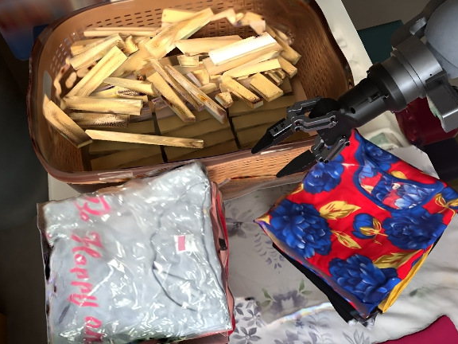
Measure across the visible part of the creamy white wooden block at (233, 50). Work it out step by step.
True span ≈ 13.1 cm
Opposite edges: (211, 59), (272, 37)
Span in pixels = sqrt((272 - 211)^2 + (59 - 37)^2) = 65 px
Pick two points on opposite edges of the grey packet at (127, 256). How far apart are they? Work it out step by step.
True span ≈ 24.3 cm
Opposite edges: (43, 267), (214, 245)
Span in pixels = sqrt((214 - 43)^2 + (267 - 245)^2) = 172 px
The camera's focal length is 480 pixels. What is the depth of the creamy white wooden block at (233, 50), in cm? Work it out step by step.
Distance from the camera = focal length * true span / span in pixels = 480 * 13.1 / 65 = 96.7 cm
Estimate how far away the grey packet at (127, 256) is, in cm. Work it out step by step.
Distance from the camera = focal length * true span / span in pixels = 480 * 24.3 / 172 = 67.8 cm
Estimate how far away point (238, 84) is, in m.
0.935
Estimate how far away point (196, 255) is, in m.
0.669
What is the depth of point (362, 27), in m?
2.117
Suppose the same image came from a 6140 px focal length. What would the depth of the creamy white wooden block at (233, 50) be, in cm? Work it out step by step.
Distance from the camera = focal length * true span / span in pixels = 6140 * 13.1 / 65 = 1237.4 cm
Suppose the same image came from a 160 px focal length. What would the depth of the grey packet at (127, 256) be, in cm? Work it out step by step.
Distance from the camera = focal length * true span / span in pixels = 160 * 24.3 / 172 = 22.6 cm
